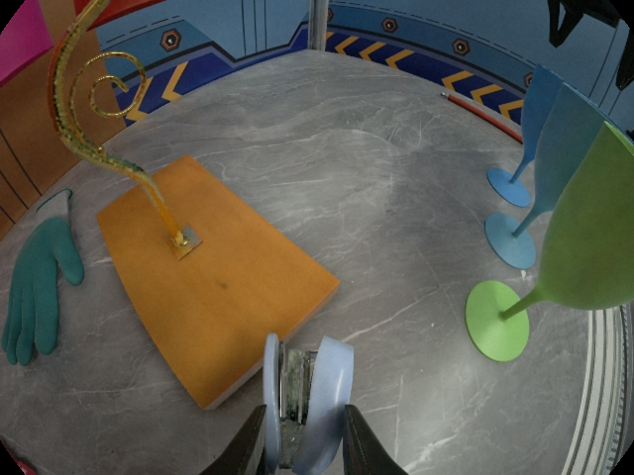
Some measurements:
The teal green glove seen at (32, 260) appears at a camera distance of 15.0 cm.
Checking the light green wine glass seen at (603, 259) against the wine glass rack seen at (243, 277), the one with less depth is the light green wine glass.
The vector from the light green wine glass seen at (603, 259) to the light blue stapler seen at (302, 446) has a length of 14.5 cm.
